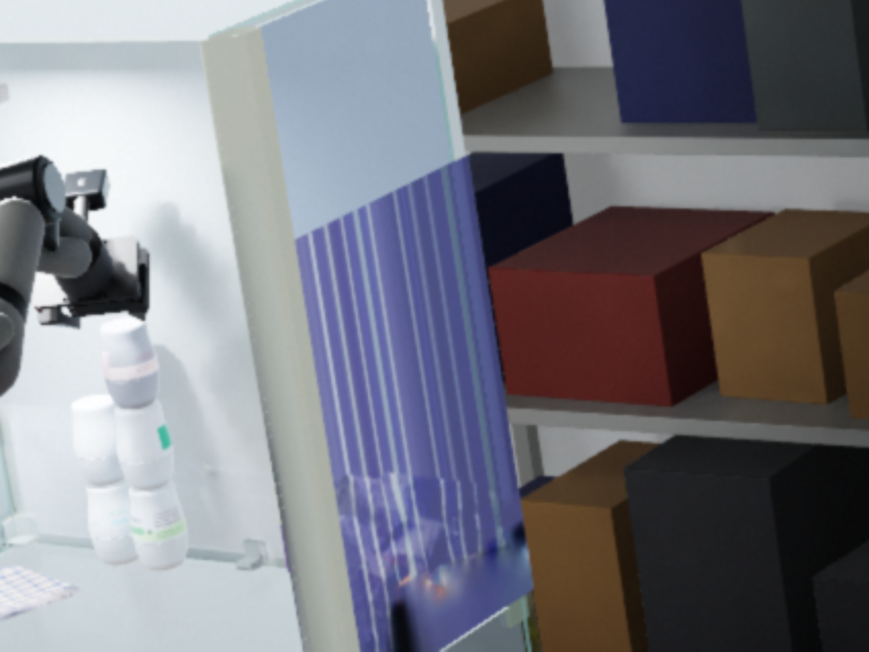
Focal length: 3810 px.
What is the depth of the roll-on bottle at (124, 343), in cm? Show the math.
Real size ~ 6.4 cm
Edges: (120, 318), (132, 379)
Size in pixels = sqrt((132 - 120)**2 + (379 - 318)**2) = 62 px
Distance = focal length * real size / size in pixels = 3810 * 6.4 / 62 = 393.3 cm
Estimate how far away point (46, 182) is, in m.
3.452
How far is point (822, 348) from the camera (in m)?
5.398
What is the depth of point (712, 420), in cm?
543.8
